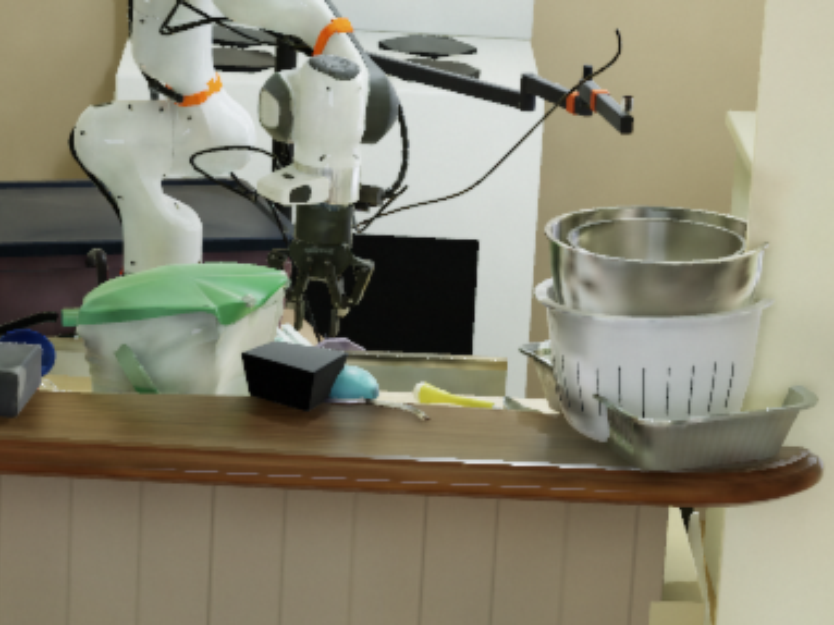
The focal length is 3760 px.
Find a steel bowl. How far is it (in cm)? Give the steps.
Pixel: (584, 253)
Opposite edges: (551, 262), (761, 262)
Size in the image = 761 - 551 = 210 px
True size ~ 23.2 cm
Distance from the camera = focal length * true size / size in the image = 3760 * 23.2 / 210 = 415.4 cm
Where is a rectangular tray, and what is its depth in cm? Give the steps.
Pixel: (724, 447)
Opposite edges: (609, 432), (790, 427)
Size in the image = sqrt((790 - 609)**2 + (432 - 427)**2) = 181 px
True size ~ 20.3 cm
Distance from the camera = focal length * true size / size in the image = 3760 * 20.3 / 181 = 421.7 cm
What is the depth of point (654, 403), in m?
4.143
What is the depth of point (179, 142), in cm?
527.4
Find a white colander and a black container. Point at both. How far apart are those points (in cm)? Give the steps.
White colander: at (597, 356), depth ~ 412.9 cm
Black container: at (297, 366), depth ~ 424.1 cm
Difference in the image plane ~ 33.8 cm
Depth difference = 424.1 - 412.9 = 11.2 cm
Straight-line distance = sqrt(difference in the image plane**2 + depth difference**2) = sqrt(33.8**2 + 11.2**2) = 35.6 cm
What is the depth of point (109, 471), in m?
4.074
